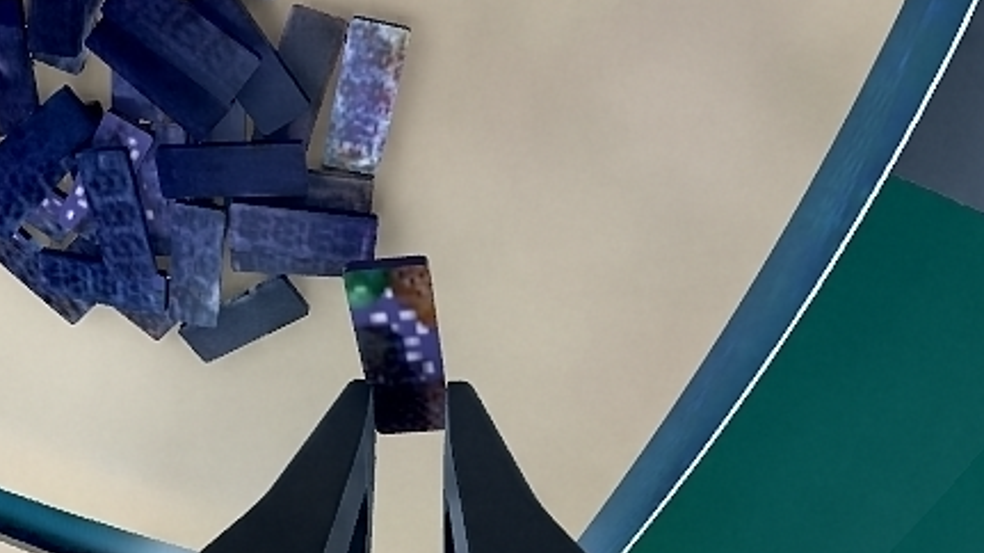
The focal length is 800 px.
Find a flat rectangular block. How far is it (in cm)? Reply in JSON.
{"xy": [402, 318], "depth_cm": 9.7}
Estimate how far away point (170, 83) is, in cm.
13.3
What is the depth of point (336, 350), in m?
0.167
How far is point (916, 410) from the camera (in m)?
1.162
